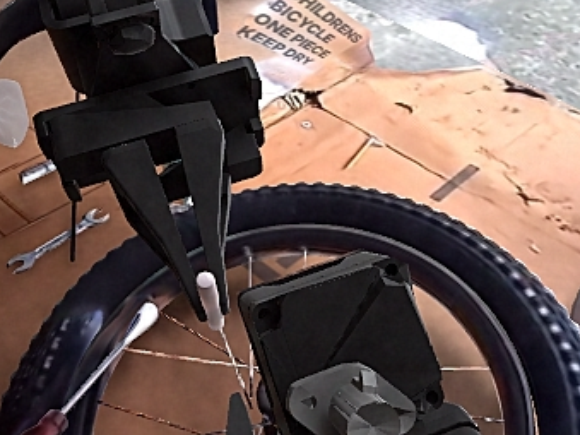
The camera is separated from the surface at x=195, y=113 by 0.335 meters.
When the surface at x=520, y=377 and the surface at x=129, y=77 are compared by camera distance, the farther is the surface at x=520, y=377.
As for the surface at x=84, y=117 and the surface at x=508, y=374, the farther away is the surface at x=508, y=374.
